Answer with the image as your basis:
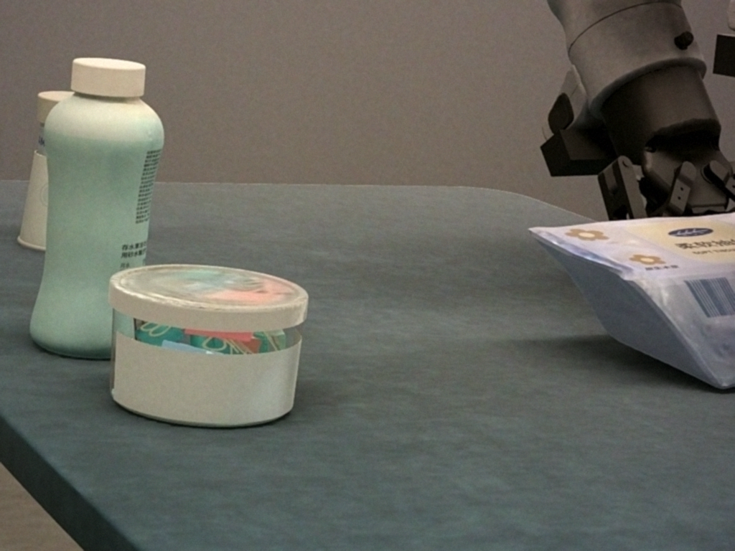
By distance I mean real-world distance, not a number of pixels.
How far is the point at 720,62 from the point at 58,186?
424mm

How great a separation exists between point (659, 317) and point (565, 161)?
9.94 inches

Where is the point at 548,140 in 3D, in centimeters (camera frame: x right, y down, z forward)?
(13.1, -9.8, 139.9)

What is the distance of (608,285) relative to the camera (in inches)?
46.85

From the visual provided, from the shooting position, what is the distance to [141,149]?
1086mm

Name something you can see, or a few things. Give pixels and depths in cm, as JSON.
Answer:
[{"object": "yogurt drink bottle", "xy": [99, 230], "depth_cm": 109.0}]

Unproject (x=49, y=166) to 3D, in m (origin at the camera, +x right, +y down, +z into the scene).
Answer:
(-0.181, -0.062, 1.098)

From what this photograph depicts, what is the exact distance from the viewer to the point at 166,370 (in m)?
0.988

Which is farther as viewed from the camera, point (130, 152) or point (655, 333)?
point (655, 333)

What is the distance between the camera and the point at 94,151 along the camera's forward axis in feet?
3.529

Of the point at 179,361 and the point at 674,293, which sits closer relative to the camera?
the point at 179,361

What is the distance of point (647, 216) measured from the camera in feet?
4.360

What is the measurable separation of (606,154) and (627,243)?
20.4 cm

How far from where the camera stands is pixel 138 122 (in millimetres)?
1084

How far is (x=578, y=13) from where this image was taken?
1.372 metres

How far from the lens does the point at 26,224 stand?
1385 mm

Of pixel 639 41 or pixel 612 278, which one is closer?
pixel 612 278

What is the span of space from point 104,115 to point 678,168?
1.443ft
